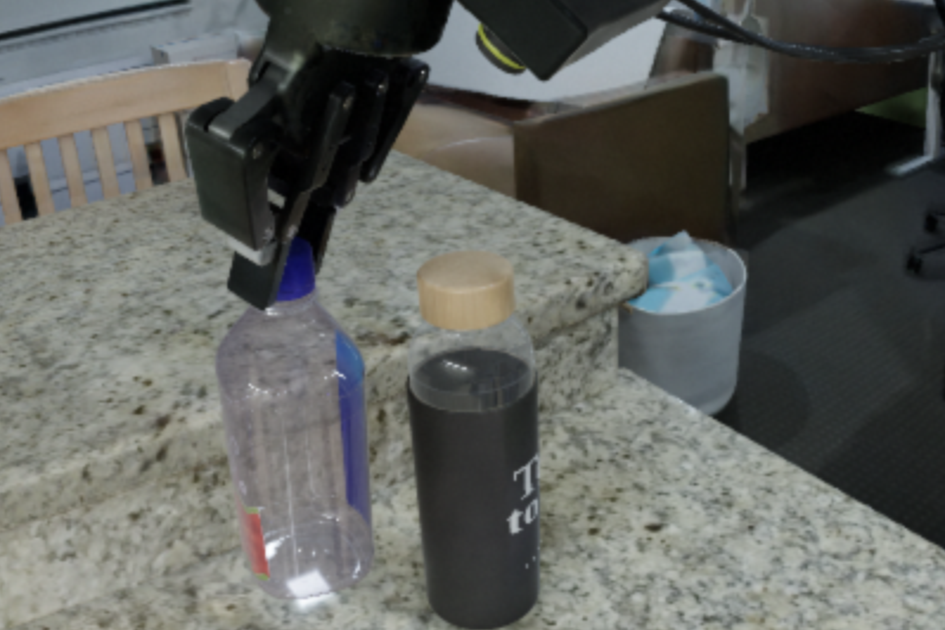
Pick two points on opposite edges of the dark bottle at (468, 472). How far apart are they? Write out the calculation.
Real span ~ 6.9 cm
Endpoints: (414, 476), (539, 469)
Apparent span = sqrt((539 - 414)**2 + (476 - 469)**2) = 125 px
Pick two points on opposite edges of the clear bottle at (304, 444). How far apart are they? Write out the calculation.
Real span ~ 6.6 cm
Endpoints: (227, 455), (369, 435)
Apparent span = sqrt((369 - 227)**2 + (455 - 435)**2) = 143 px
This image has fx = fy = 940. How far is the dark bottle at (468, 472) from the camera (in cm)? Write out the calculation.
Depth = focal length * real span / apparent span = 940 * 6.9 / 125 = 51.9 cm
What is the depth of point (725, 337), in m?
2.016
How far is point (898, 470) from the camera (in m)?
1.824
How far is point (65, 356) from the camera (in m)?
0.664
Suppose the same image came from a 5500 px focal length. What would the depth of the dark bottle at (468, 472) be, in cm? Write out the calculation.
Depth = focal length * real span / apparent span = 5500 * 6.9 / 125 = 303.6 cm
